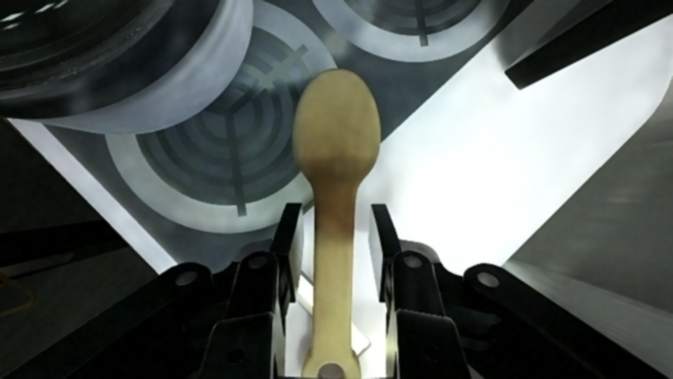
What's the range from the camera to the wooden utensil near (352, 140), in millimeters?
around 117 millimeters
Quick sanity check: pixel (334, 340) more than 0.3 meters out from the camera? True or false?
false
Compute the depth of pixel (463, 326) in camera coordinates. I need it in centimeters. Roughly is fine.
around 7 centimeters
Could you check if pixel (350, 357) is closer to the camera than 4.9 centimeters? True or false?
false
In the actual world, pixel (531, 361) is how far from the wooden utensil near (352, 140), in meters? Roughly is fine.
around 0.09 meters
